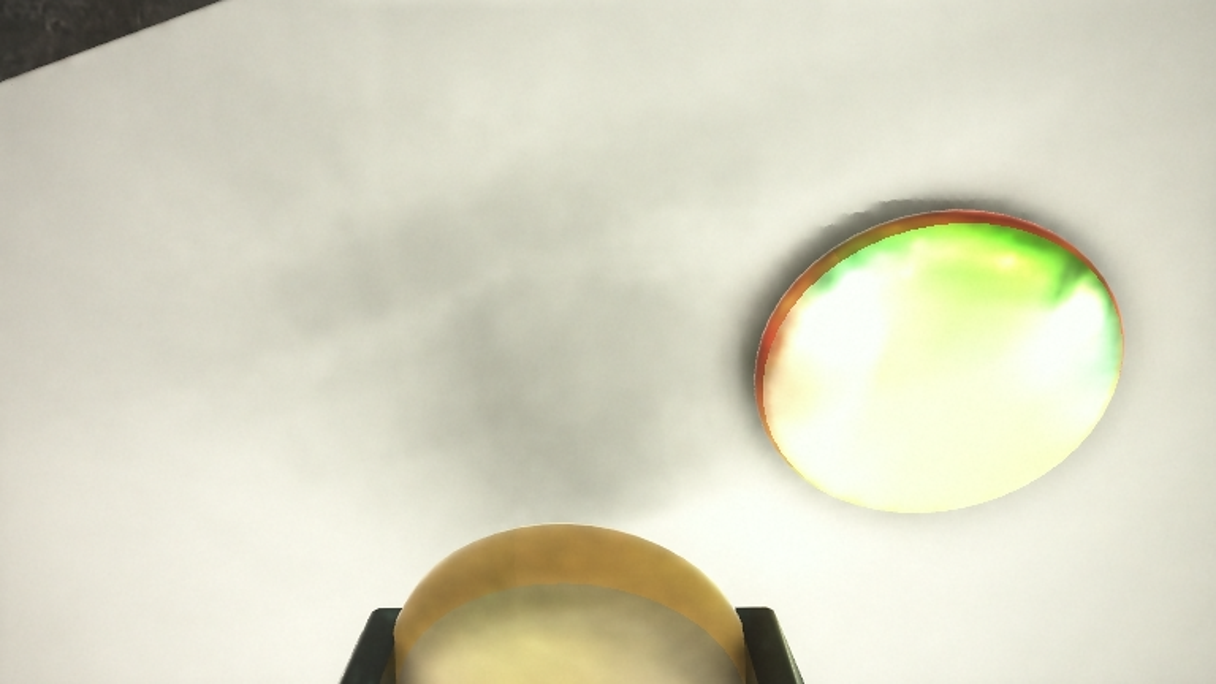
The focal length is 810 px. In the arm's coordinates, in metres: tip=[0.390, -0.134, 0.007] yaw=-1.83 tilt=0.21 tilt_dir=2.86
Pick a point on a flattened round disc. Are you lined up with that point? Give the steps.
Flattened round disc: pixel (1014, 360)
Going straight down, the gripper lands at: (583, 497)
Offset right in the image: about 0.087 m
Offset up in the image: about 0.042 m
Image right, in the arm's axes = (cos(yaw), sin(yaw)) = (cos(-1.83), sin(-1.83)) = (-0.256, -0.967)
Image up, in the arm's axes = (-sin(yaw), cos(yaw)) = (0.967, -0.256)
Move = offset right * image right + offset up * image up = 0.087 * (-0.256, -0.967) + 0.042 * (0.967, -0.256) = (0.018, -0.095) m
Goal = tip + move = (0.390, -0.134) + (0.018, -0.095) = (0.408, -0.229) m
Distance to move = sqrt(0.018^2 + (-0.095)^2) = 0.097 m
Lined up (within 0.02 m)? 0.097 >= 0.02, so no
